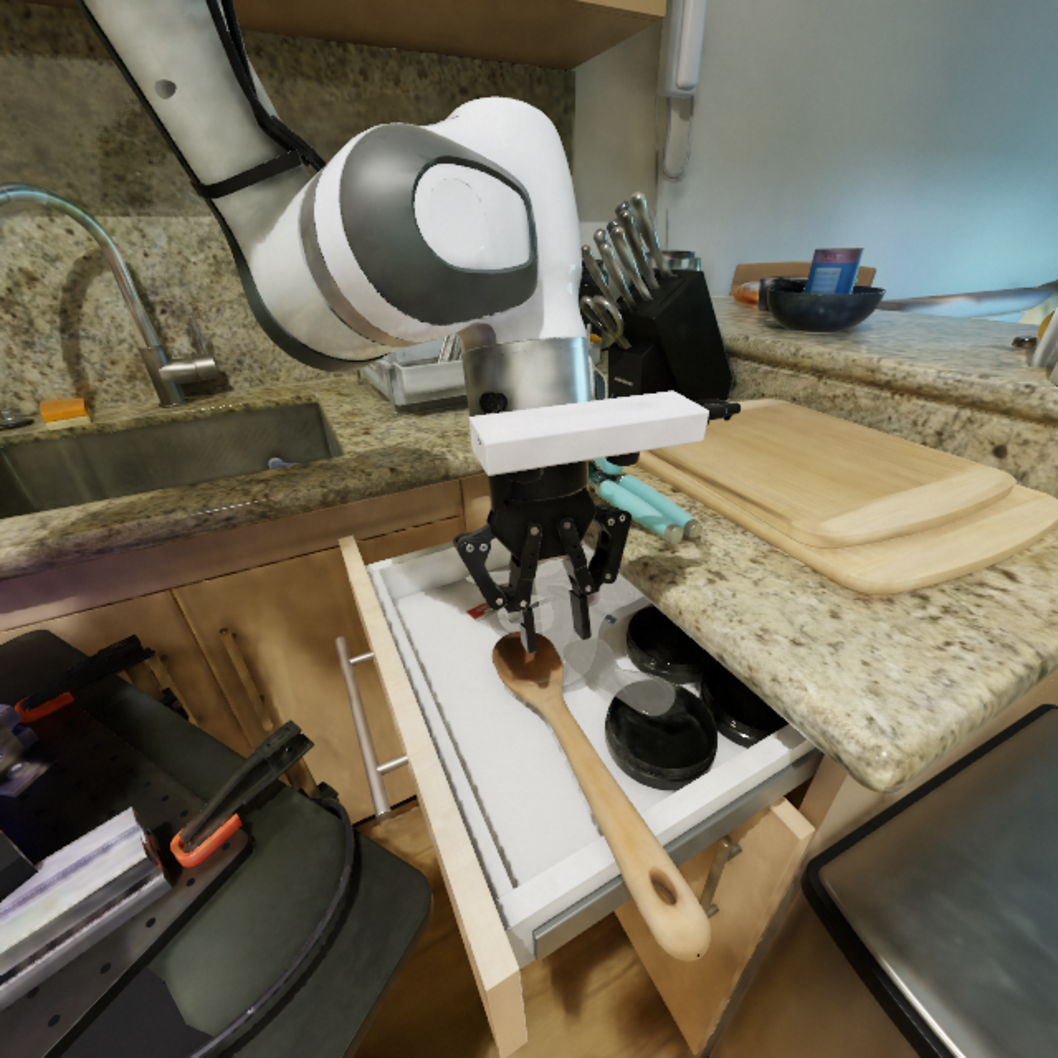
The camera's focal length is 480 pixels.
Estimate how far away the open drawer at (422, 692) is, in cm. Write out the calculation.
True size ≈ 43.7 cm
Opposite edges: (342, 537), (555, 950)
Size in pixels = sqrt((555 - 342)^2 + (950 - 537)^2) = 465 px
Distance from the camera = focal length * true size / size in pixels = 480 * 43.7 / 465 = 45.1 cm
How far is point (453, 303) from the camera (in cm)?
24.2
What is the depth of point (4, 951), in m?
0.263
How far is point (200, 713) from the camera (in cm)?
71.9
